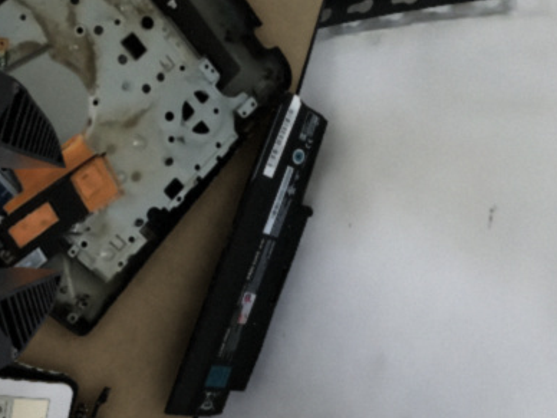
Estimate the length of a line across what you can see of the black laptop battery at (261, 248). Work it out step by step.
Physical size ≈ 20.7 cm
Edges: (200, 416), (312, 109)
Size in the image = √((312 − 200)² + (416 − 109)²) = 327 px
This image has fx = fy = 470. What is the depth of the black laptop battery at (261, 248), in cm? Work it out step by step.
Depth = focal length × physical size / size in the image = 470 × 20.7 / 327 = 29.8 cm
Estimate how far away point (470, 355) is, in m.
0.206
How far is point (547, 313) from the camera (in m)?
0.183
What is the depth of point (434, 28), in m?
0.282
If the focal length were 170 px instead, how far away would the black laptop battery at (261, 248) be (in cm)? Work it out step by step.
Depth = focal length × physical size / size in the image = 170 × 20.7 / 327 = 10.8 cm
